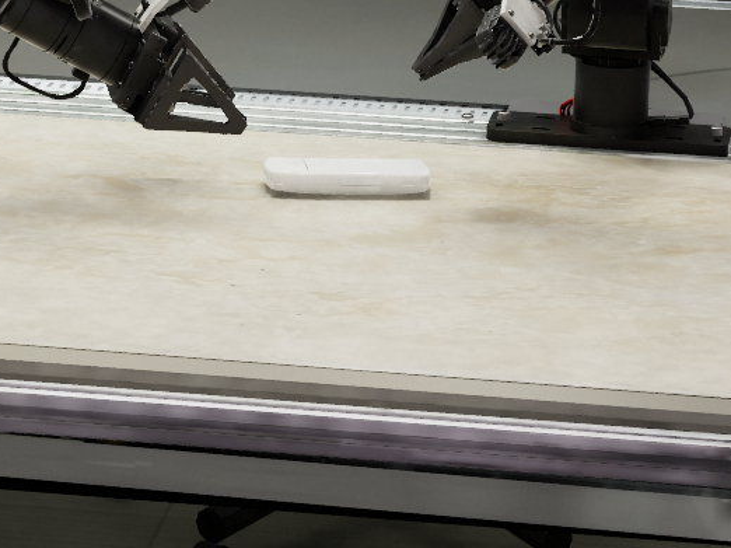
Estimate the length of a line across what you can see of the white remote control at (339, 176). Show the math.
Actual span ≈ 13.2 cm
Edge pixels: (263, 176), (429, 176)
Span in the image = 429 − 263 = 166 px
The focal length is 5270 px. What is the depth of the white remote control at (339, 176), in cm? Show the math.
Distance from the camera = focal length × actual span / span in the image = 5270 × 13.2 / 166 = 419.1 cm
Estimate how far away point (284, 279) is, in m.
3.926
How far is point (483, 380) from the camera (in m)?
3.680
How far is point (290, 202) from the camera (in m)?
4.157
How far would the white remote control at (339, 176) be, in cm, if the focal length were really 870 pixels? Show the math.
Distance from the camera = focal length × actual span / span in the image = 870 × 13.2 / 166 = 69.2 cm
